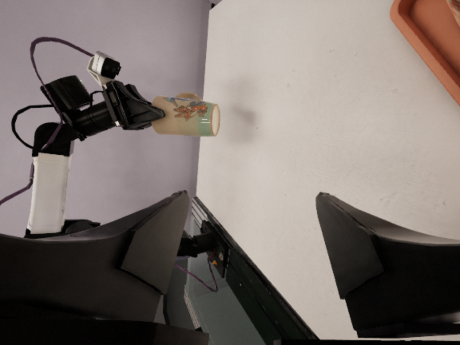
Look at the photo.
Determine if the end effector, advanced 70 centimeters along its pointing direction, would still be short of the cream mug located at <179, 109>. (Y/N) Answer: N.
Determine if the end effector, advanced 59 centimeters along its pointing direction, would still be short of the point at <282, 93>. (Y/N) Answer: N.
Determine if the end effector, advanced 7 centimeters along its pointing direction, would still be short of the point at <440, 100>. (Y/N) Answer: Y.
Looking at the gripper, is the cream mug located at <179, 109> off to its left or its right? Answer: Left.
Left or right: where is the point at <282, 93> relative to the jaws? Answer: Right.
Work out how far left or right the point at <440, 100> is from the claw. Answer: Right by 21.0 centimeters.
